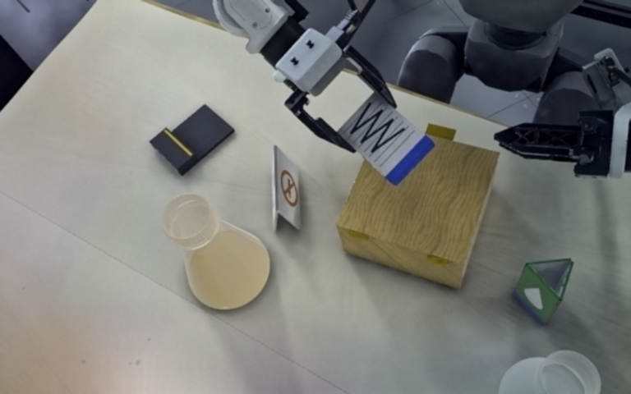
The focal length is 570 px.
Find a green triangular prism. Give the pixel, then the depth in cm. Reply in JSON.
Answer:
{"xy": [548, 279], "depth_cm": 61.1}

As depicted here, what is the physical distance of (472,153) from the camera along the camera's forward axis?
2.149 ft

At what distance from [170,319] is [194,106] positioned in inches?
12.81

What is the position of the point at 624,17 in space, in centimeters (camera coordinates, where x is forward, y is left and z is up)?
(162.1, -87.0, 50.6)

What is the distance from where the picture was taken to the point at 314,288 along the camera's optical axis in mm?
692

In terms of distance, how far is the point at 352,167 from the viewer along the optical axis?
763 mm

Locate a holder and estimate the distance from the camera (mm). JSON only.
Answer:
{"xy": [170, 145], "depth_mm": 803}

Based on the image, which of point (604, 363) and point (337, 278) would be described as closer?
point (604, 363)

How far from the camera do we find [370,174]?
0.66 meters

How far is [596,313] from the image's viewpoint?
626mm

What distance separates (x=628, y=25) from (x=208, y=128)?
1.38m

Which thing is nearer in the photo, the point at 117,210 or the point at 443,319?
the point at 443,319

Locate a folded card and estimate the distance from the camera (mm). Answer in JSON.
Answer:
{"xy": [287, 171], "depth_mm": 735}

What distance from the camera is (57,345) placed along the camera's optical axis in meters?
0.71

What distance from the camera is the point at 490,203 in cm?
70.7

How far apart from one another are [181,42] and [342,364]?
57.6 centimetres

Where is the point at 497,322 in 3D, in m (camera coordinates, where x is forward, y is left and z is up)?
(0.638, -0.202, -0.140)

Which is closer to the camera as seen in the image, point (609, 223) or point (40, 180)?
point (609, 223)

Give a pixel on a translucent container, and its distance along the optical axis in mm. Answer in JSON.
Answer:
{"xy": [242, 269], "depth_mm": 653}

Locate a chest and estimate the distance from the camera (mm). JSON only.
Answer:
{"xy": [440, 209], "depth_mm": 628}

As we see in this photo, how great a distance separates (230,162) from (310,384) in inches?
12.69

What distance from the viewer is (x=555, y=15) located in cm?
74.2
